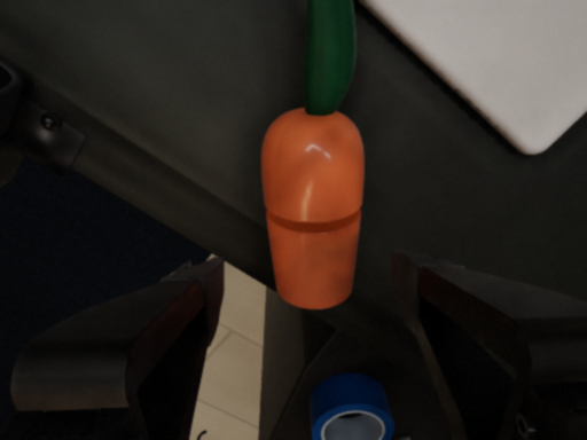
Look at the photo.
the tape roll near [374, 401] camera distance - 48.3 centimetres
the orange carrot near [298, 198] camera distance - 14.2 centimetres
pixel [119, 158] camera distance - 17.3 centimetres
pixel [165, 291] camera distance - 10.3 centimetres
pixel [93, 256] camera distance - 106.6 centimetres
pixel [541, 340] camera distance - 6.9 centimetres
